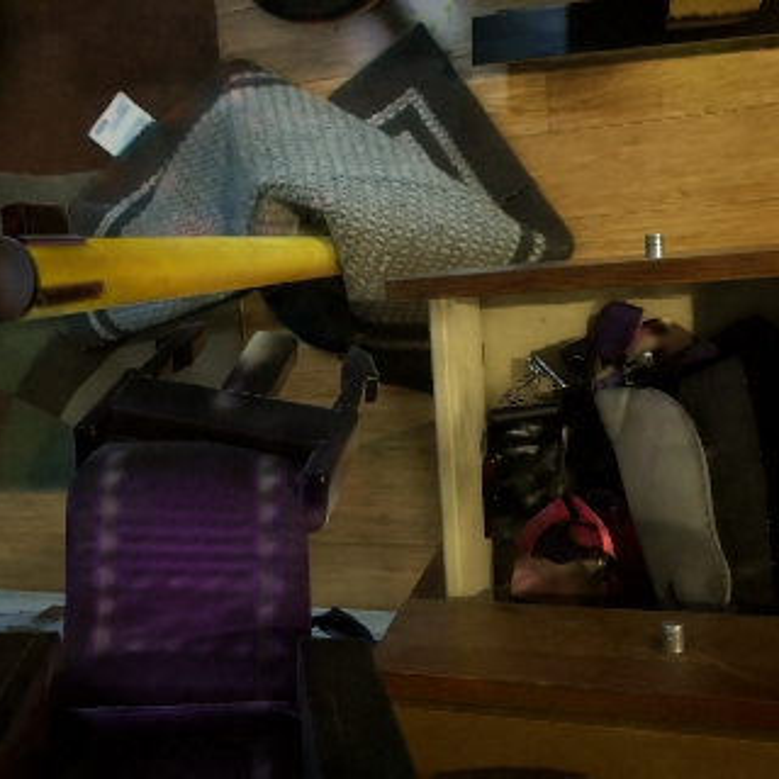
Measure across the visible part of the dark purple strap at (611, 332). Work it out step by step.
Actual size ≈ 4.9 cm
Endpoints: (598, 355), (628, 304)
Size in the image = √((628 - 598)² + (355 - 304)²) = 59 px
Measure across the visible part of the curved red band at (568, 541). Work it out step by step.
Actual size ≈ 5.2 cm
Endpoints: (550, 560), (596, 515)
Size in the image = √((596 - 550)² + (560 - 515)²) = 64 px
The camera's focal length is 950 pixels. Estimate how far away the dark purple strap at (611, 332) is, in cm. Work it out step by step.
Distance = focal length × actual size / size in the image = 950 × 4.9 / 59 = 78.9 cm
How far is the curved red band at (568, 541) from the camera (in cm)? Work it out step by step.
Distance = focal length × actual size / size in the image = 950 × 5.2 / 64 = 77.2 cm
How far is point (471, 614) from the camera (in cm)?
64.6
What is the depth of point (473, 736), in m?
0.546
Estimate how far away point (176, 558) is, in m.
0.100
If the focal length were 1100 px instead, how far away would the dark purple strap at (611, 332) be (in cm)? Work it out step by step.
Distance = focal length × actual size / size in the image = 1100 × 4.9 / 59 = 91.4 cm
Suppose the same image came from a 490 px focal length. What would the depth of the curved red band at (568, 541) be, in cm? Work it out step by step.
Distance = focal length × actual size / size in the image = 490 × 5.2 / 64 = 39.8 cm
